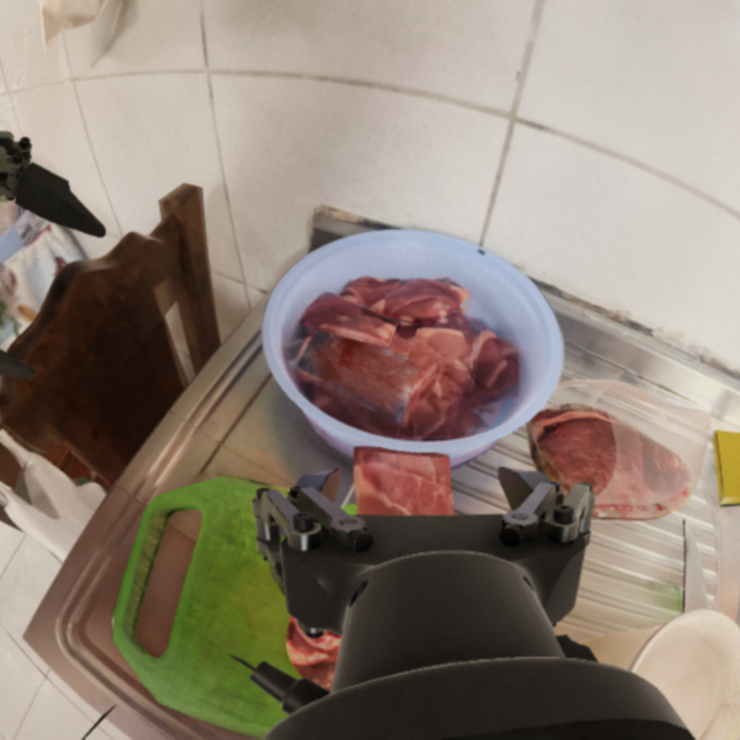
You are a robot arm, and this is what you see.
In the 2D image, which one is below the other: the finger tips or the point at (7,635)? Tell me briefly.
The point at (7,635) appears below the finger tips in the 2D image.
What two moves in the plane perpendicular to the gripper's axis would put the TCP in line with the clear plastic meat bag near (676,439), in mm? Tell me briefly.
Go 240 millimeters right and 15 millimeters down.
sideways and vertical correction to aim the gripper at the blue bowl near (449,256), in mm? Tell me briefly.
Go 39 millimeters right and 160 millimeters up.
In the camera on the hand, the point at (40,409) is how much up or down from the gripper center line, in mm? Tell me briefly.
Move 14 millimeters up.
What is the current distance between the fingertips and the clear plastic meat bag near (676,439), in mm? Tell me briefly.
It's 258 millimeters.
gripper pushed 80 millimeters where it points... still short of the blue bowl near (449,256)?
Yes.
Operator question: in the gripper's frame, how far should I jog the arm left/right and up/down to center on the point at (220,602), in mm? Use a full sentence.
It's 141 millimeters left and 115 millimeters down in the gripper's frame.
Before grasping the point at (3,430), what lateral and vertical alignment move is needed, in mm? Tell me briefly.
Go 348 millimeters left and 2 millimeters up.
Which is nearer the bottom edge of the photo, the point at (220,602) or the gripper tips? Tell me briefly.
The point at (220,602) is closer to the bottom edge than the gripper tips.
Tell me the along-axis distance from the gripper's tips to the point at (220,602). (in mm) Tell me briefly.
Roughly 19 millimeters.
